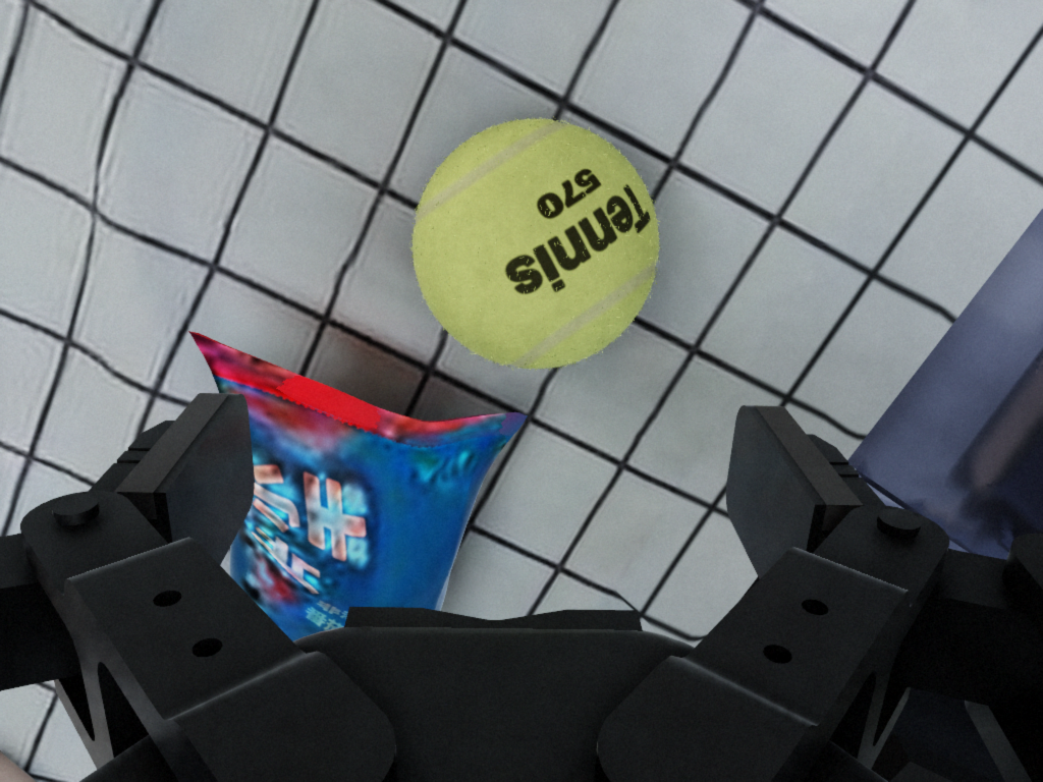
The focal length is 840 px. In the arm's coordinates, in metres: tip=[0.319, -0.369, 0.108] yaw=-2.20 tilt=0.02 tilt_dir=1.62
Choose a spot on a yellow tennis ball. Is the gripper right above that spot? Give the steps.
Yellow tennis ball: at (571, 243)
Spot straight below the gripper: (497, 328)
Offset right in the image ~ 0.017 m
Offset up in the image ~ 0.022 m
Image right, in the arm's axes = (cos(yaw), sin(yaw)) = (cos(-2.20), sin(-2.20)) = (-0.589, -0.808)
Image up, in the arm's axes = (-sin(yaw), cos(yaw)) = (0.808, -0.589)
Move = offset right * image right + offset up * image up = 0.017 * (-0.589, -0.808) + 0.022 * (0.808, -0.589) = (0.008, -0.027) m
Target = tip + move = (0.319, -0.369) + (0.008, -0.027) = (0.327, -0.396) m
Distance to move = sqrt(0.008**2 + (-0.027)**2) = 0.028 m
Lined up (within 0.02 m)? 0.028 >= 0.02, so no
